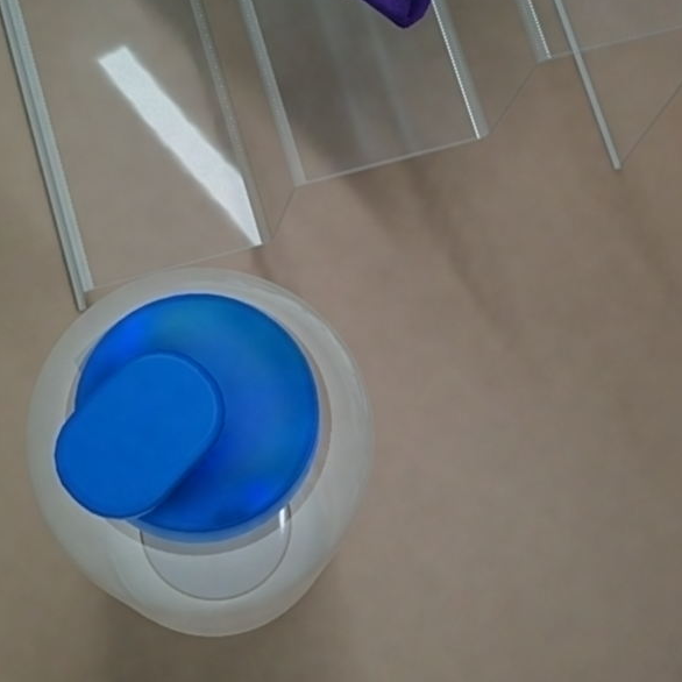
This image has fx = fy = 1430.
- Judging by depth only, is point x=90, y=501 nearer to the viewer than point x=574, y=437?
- Yes.
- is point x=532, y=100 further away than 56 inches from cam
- No.
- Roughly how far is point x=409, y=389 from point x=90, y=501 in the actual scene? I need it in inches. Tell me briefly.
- Estimated: 11.2 inches.
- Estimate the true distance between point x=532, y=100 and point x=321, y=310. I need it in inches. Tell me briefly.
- About 5.4 inches, straight-line.
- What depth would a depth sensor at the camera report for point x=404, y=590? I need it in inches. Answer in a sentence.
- It's 23.0 inches away.
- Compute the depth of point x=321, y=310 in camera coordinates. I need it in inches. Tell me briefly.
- Somewhere near 24.0 inches.
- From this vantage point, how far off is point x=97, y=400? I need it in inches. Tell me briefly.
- Approximately 13.4 inches.
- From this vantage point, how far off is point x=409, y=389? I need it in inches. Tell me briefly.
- Depth: 23.8 inches.
